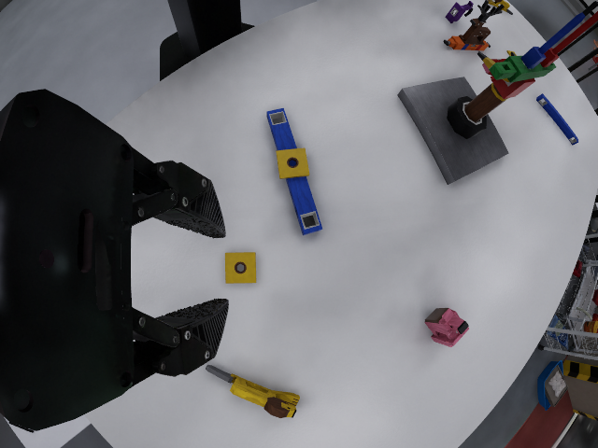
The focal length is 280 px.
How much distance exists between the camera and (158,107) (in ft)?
0.857

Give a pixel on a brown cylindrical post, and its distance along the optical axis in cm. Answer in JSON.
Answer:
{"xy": [481, 106], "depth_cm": 23.4}

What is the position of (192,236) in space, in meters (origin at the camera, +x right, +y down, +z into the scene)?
(-0.100, 0.012, 0.245)

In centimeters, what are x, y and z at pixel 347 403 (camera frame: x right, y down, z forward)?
(4.9, 18.1, 23.4)

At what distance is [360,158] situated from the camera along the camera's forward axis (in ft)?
0.902

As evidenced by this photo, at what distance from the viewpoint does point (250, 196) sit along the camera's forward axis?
0.257m

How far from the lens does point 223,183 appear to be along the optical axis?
0.256m

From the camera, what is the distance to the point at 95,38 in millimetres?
1081

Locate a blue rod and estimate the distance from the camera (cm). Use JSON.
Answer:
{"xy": [535, 55], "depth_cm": 13.5}

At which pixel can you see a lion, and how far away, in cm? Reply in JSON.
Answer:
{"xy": [283, 409], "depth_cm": 19.7}

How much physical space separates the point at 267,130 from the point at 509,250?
1.084 ft

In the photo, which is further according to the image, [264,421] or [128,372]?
[264,421]

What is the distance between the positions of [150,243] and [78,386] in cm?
21.6

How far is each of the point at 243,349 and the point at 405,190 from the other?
22.8 cm

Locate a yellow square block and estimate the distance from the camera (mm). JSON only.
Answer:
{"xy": [234, 277], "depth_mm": 239}

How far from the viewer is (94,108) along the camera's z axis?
1.023 metres

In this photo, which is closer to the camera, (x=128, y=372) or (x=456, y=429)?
(x=128, y=372)

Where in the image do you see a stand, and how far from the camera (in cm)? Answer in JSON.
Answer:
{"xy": [452, 145], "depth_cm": 27.5}

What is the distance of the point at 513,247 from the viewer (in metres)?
0.282

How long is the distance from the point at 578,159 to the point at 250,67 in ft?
2.066

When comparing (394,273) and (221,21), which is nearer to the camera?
(394,273)

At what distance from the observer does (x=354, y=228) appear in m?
0.262
